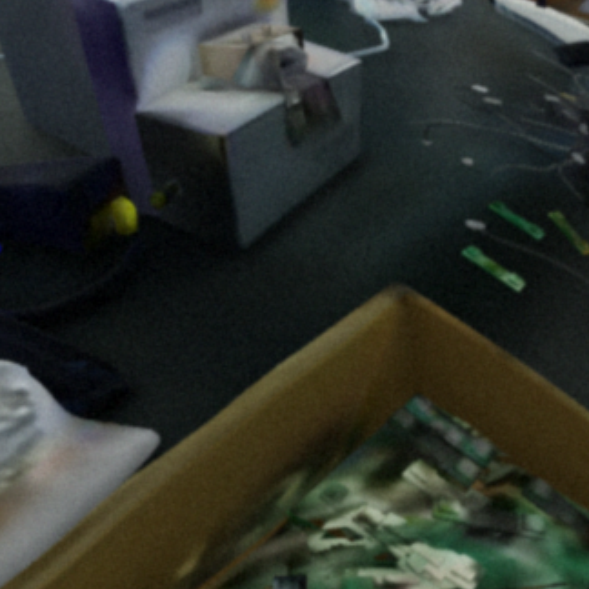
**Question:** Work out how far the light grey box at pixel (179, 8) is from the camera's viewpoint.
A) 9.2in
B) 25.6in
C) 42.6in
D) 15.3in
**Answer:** A

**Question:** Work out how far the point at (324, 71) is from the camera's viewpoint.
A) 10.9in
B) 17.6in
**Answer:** A

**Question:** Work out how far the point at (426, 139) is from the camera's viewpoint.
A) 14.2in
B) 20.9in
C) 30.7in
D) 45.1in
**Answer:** A

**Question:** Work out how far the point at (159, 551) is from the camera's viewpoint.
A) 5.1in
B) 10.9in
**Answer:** A

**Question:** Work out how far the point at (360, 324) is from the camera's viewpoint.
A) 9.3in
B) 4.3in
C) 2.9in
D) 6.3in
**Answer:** D

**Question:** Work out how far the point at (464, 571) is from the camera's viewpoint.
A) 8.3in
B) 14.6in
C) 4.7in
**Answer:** C

